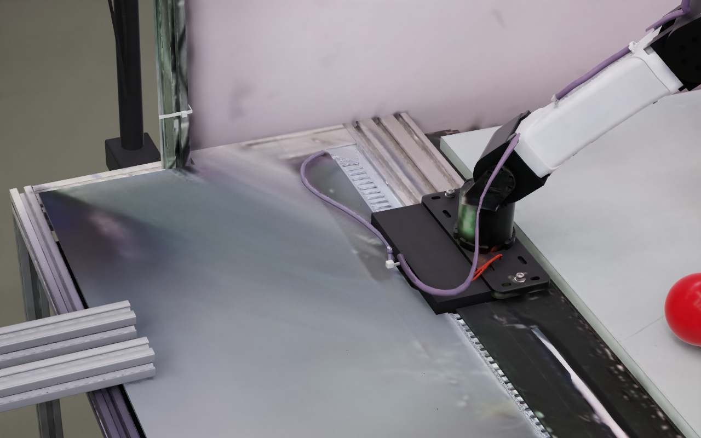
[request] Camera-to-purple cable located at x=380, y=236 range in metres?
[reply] 1.8 m
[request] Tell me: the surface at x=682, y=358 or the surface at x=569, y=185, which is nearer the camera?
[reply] the surface at x=682, y=358
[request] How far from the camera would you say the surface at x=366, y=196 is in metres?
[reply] 1.8 m
